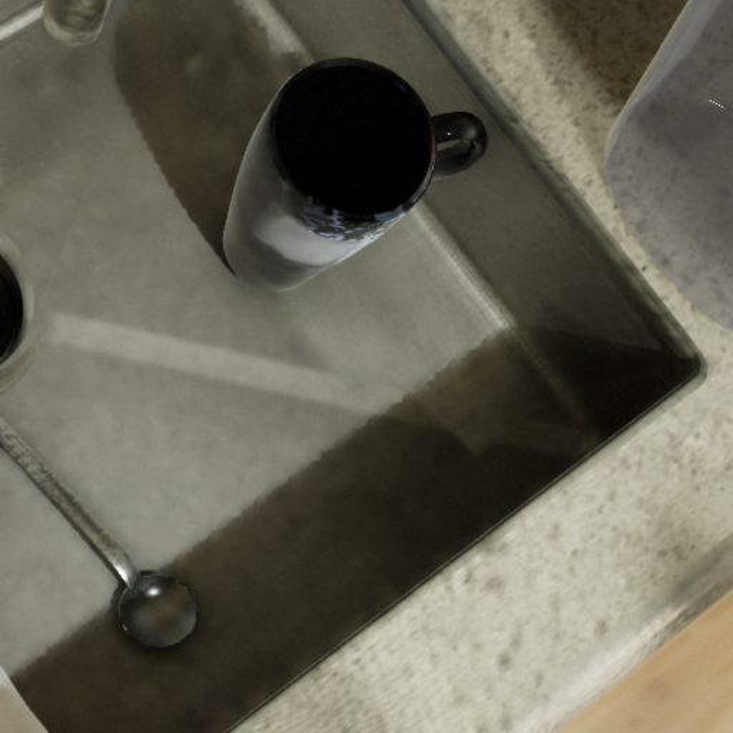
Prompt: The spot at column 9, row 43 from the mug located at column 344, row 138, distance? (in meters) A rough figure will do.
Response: Roughly 0.2 m

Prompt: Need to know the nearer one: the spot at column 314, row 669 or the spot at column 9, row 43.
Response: The spot at column 314, row 669

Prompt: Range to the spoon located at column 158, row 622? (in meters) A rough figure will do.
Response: Roughly 1.3 m

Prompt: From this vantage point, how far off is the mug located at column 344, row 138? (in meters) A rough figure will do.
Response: Roughly 1.3 m

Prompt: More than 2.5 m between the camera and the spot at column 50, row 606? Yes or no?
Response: No

